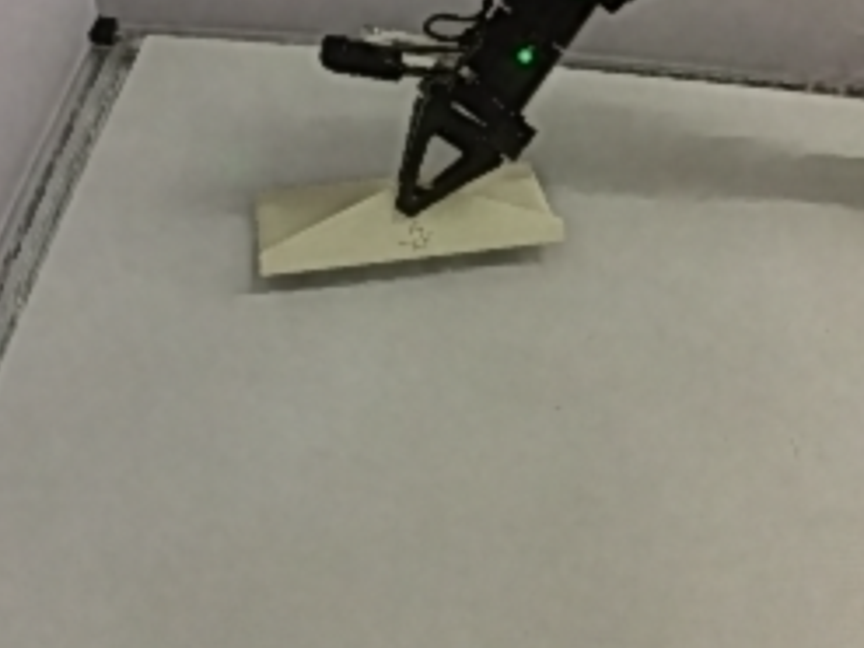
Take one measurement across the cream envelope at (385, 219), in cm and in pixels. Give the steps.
Actual size: about 21.7 cm
Opposite edges: (258, 233), (544, 202)
Size in the image = sqrt((544 - 258)^2 + (233 - 202)^2) = 288 px
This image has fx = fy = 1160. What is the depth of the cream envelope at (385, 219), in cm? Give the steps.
Distance = focal length * actual size / size in the image = 1160 * 21.7 / 288 = 87.4 cm
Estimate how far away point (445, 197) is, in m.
0.81
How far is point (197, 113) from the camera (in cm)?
96.7
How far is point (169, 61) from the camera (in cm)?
101.7
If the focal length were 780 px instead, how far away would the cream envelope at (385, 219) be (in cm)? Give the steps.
Distance = focal length * actual size / size in the image = 780 * 21.7 / 288 = 58.8 cm
